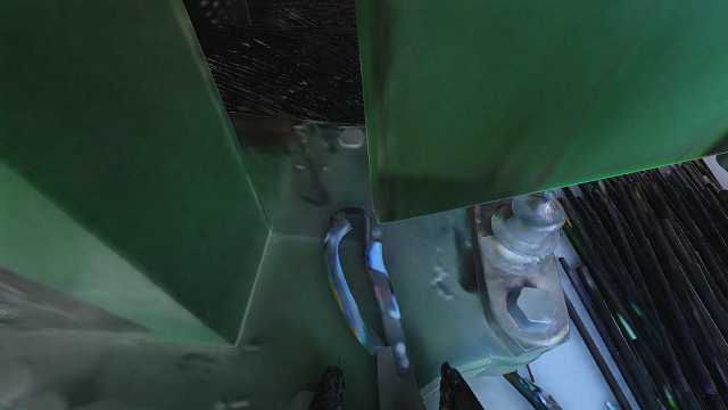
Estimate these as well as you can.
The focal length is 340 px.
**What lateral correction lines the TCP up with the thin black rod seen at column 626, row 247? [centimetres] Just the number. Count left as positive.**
-11.4

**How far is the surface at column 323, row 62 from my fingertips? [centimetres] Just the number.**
20.0

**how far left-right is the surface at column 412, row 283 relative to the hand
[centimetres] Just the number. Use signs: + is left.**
-1.2

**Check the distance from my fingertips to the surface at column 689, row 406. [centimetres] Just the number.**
11.7

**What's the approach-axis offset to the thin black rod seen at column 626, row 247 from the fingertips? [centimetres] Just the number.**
6.2

